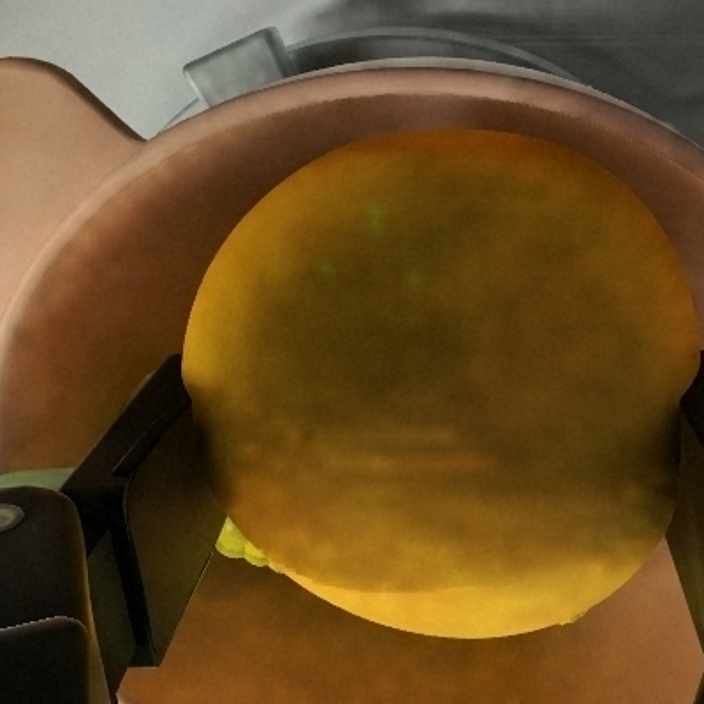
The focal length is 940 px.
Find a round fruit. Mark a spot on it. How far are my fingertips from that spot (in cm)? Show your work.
Where the fingertips would meet: at (445, 398), depth ≈ 13.1 cm
Round fruit: at (414, 294), depth ≈ 9.3 cm
Forward = object depth - fingertip depth = 9.3 - 13.1 = -3.8 cm
Right of the fingertips ≈ -0.2 cm
Down from the fingertips ≈ -1.2 cm
Distance = √(forward² + right² + down²) = √((-3.8)² + (-0.2)² + (-1.2)²) = 4.0 cm
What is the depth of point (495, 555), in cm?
9.9
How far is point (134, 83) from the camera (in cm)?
17.9
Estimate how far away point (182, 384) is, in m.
0.112
